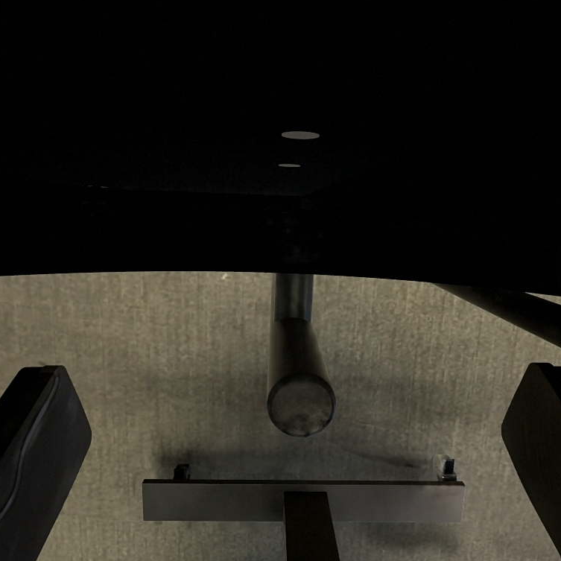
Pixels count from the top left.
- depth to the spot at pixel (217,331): 82 centimeters
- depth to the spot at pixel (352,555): 92 centimeters
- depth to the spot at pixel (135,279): 80 centimeters
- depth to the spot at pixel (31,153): 17 centimeters
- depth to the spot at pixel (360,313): 82 centimeters
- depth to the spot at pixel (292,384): 7 centimeters
